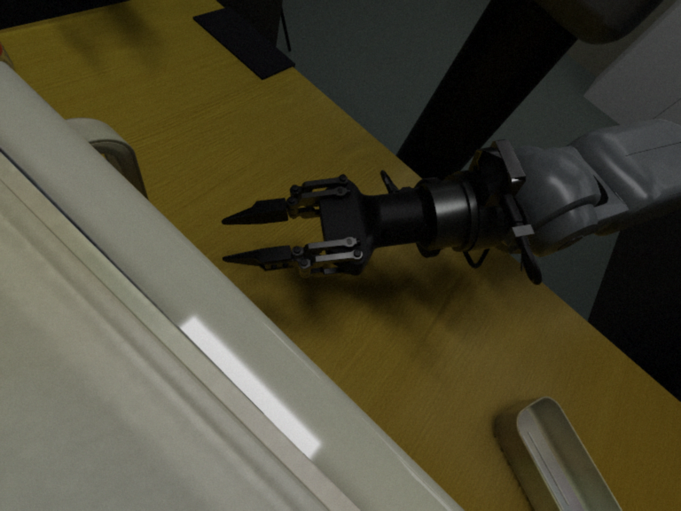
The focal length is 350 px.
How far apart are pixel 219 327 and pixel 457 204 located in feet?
0.72

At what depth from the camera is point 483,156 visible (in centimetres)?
29.0

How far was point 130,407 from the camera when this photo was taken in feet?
0.41

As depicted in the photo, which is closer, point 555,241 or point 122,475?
point 122,475

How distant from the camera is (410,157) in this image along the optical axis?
2.251 ft

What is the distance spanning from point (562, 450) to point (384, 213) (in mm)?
385

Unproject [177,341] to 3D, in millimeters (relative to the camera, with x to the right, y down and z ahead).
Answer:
(-65, 35, 139)

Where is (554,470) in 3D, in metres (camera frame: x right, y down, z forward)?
(0.263, 0.264, 0.425)

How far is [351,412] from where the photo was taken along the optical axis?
148 millimetres

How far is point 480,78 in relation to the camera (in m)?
0.51

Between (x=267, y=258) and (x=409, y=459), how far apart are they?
0.633 ft

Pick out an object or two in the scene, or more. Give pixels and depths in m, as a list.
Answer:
- small open container (567, 479): 0.425 m

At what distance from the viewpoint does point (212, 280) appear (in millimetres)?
155

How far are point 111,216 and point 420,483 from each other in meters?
0.18

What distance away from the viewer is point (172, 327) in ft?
0.46

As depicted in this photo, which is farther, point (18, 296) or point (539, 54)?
point (539, 54)

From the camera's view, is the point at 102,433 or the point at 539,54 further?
the point at 539,54

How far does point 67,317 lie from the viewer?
0.13 meters
